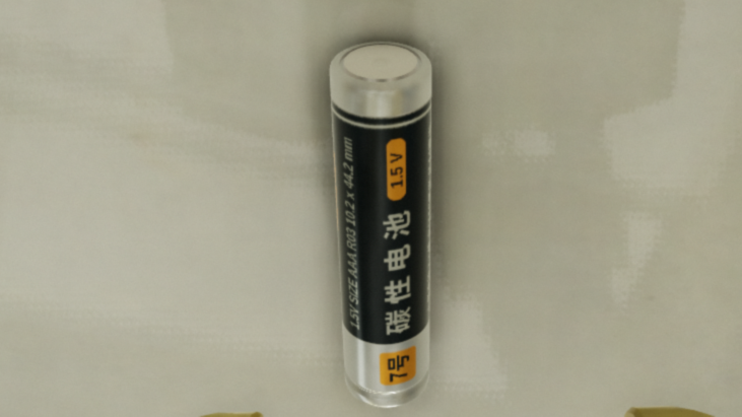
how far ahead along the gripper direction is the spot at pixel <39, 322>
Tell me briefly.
3.0 cm or so.
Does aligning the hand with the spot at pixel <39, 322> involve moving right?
nope
